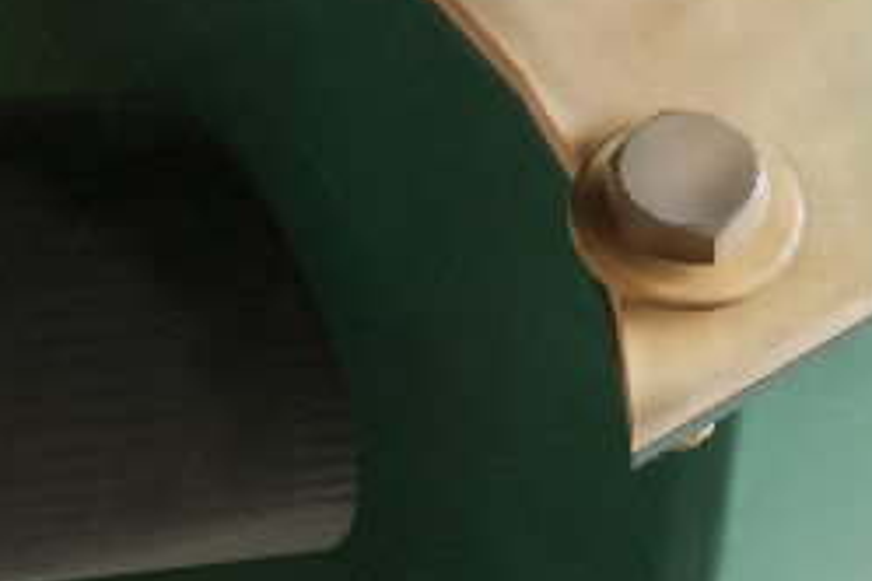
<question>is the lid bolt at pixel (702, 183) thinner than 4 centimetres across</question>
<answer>yes</answer>
